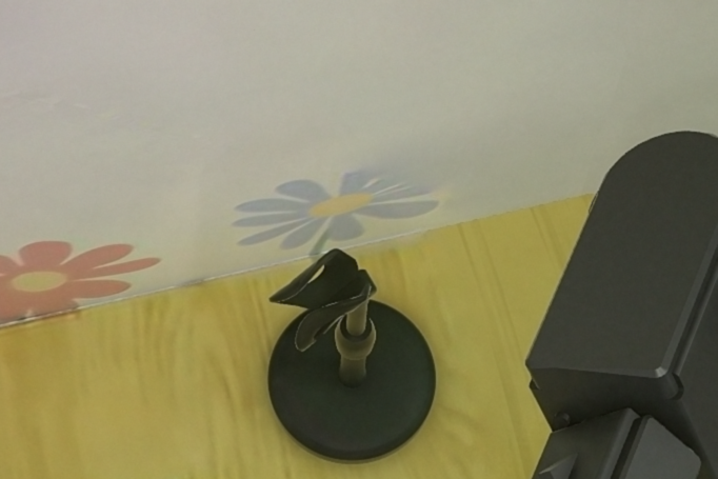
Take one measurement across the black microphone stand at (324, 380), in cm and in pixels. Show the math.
True size ≈ 10.9 cm
Edge pixels: (276, 418), (407, 317)
Apparent size = √((407 - 276)² + (418 - 317)²) = 165 px
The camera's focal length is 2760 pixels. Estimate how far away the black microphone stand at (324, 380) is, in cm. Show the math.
Depth = focal length × true size / apparent size = 2760 × 10.9 / 165 = 182.3 cm
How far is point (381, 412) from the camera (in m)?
1.782
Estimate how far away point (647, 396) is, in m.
1.391
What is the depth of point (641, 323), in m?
1.398
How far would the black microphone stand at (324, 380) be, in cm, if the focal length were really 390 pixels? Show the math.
Depth = focal length × true size / apparent size = 390 × 10.9 / 165 = 25.8 cm
